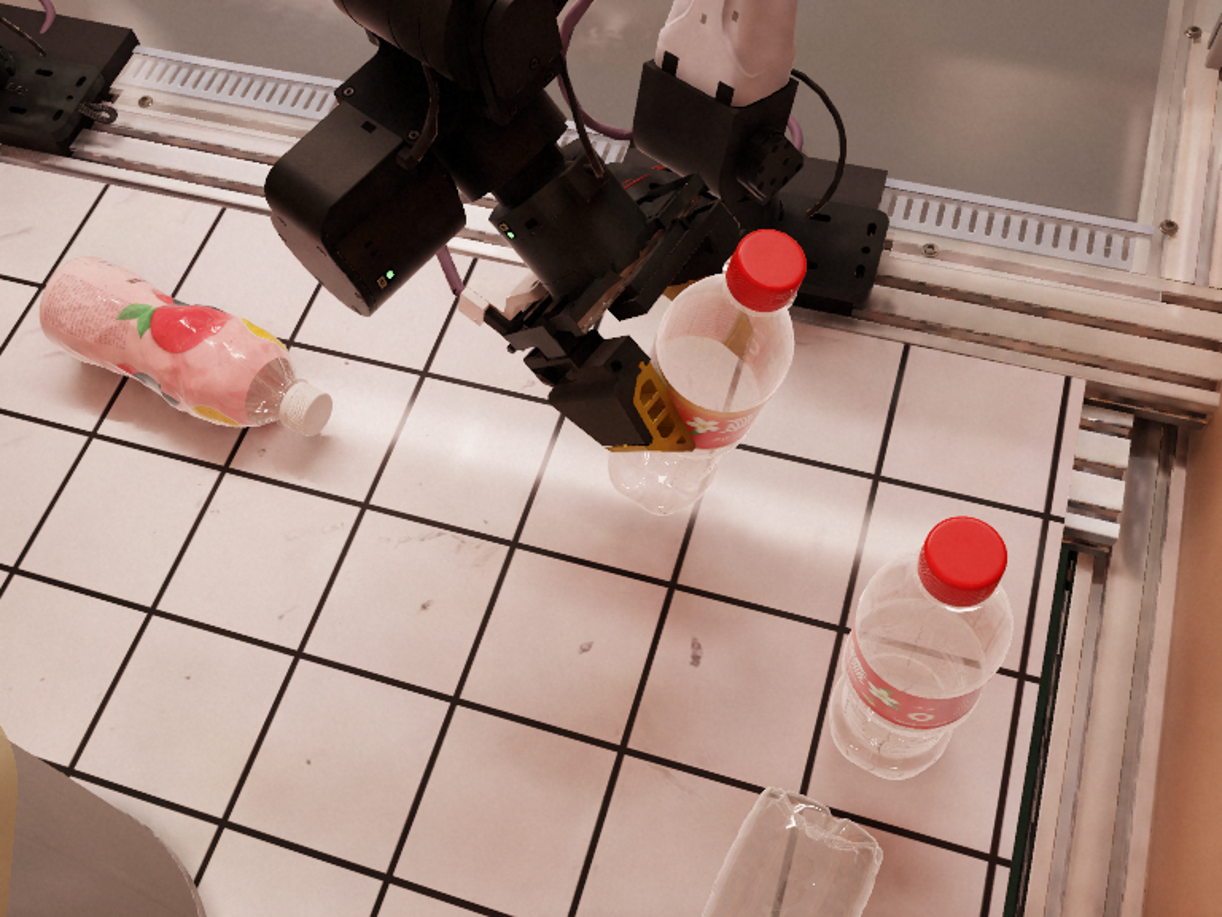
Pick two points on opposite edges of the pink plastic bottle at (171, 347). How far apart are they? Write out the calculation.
Real size ~ 6.1 cm
Endpoints: (154, 390), (190, 304)
Size in pixels = sqrt((190 - 154)**2 + (390 - 304)**2) = 93 px
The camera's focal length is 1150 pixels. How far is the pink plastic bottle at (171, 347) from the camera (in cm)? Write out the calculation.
Distance = focal length * real size / size in pixels = 1150 * 6.1 / 93 = 75.4 cm
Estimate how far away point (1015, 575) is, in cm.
65.9
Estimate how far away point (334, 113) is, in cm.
45.7
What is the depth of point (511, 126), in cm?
48.0
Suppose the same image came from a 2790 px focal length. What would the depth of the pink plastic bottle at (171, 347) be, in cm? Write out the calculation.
Distance = focal length * real size / size in pixels = 2790 * 6.1 / 93 = 183.0 cm
